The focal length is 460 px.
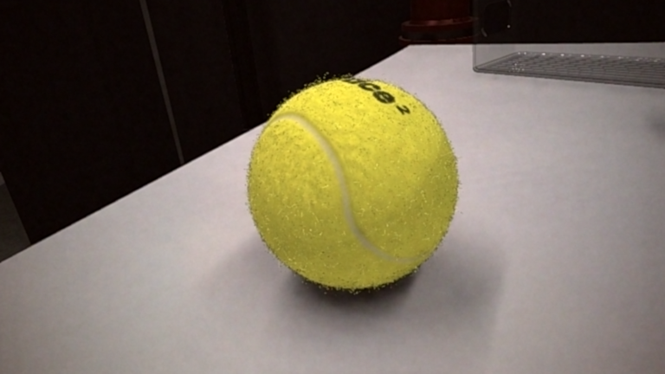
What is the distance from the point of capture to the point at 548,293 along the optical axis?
0.475ft

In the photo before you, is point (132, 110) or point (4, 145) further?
point (132, 110)

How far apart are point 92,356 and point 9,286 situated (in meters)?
0.063

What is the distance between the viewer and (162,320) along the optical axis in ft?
0.488

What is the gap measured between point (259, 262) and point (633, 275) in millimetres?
127

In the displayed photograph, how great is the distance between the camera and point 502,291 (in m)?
0.148

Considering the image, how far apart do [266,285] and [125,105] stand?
6.677 ft

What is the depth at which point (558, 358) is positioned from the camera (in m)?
0.121

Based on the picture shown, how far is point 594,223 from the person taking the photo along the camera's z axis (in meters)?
0.179

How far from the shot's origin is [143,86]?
6.677 feet

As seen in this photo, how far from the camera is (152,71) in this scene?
2.070 m

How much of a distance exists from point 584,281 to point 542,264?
0.046 ft

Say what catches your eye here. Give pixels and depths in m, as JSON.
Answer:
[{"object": "yellow tennis ball", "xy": [371, 201], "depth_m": 0.115}]

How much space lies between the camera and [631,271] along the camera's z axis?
15.1cm

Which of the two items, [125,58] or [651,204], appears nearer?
[651,204]

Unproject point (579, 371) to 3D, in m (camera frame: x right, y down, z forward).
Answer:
(0.062, 0.047, 0.117)

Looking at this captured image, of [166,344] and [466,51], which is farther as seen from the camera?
[466,51]

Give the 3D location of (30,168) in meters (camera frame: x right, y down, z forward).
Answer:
(-1.088, -0.067, 1.672)
